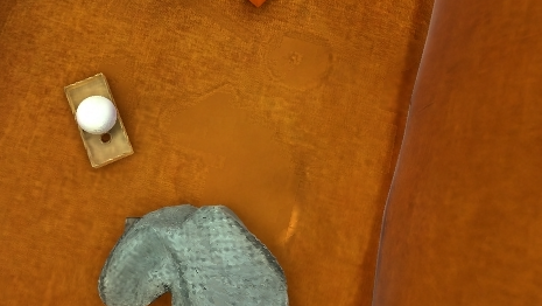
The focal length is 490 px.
depth to the white egg-shaped ball at column 89, row 113 ... 0.450 metres
the grey cloth at column 232, row 276 observed depth ... 0.398 metres
the spot at pixel column 71, row 108 depth estimate ... 0.480 metres
the spot at pixel column 155, row 96 distance from viewpoint ... 0.495 metres
camera depth of the spot at pixel column 257, row 304 ... 0.413 metres
camera range to the spot at pixel column 375, row 39 ... 0.516 metres
more distant: the spot at pixel column 423, row 139 or the spot at pixel column 366, row 238 ... the spot at pixel column 366, row 238
